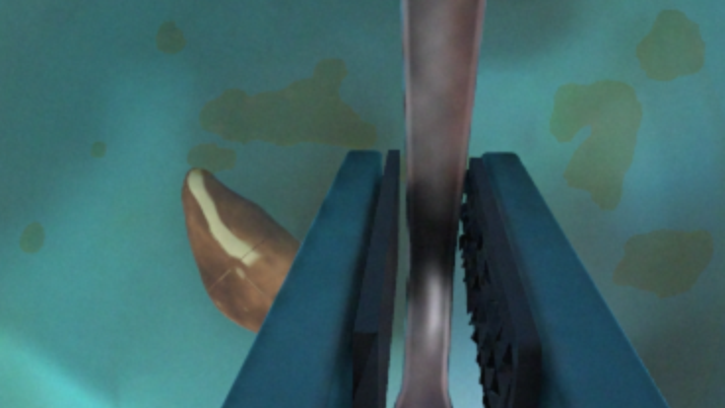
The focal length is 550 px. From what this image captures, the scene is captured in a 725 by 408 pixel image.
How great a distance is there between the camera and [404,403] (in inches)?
3.55

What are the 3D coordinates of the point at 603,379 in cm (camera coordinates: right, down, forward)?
(1.8, 1.3, 4.0)

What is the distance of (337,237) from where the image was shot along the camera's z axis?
6.3 centimetres

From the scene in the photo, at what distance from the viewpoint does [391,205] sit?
70 mm

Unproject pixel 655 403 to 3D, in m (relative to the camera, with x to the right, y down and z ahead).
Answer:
(0.020, 0.014, 0.037)

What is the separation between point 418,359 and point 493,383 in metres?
0.035

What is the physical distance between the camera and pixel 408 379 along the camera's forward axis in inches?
3.47

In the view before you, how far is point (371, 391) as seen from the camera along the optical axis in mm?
47

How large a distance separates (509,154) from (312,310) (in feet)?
0.176

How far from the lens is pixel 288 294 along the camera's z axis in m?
0.051

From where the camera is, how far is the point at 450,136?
81 mm

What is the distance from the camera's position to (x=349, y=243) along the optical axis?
0.201 feet

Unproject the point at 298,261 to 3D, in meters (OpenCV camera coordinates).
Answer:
(-0.007, 0.006, 0.058)

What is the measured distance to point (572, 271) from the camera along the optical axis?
0.055m
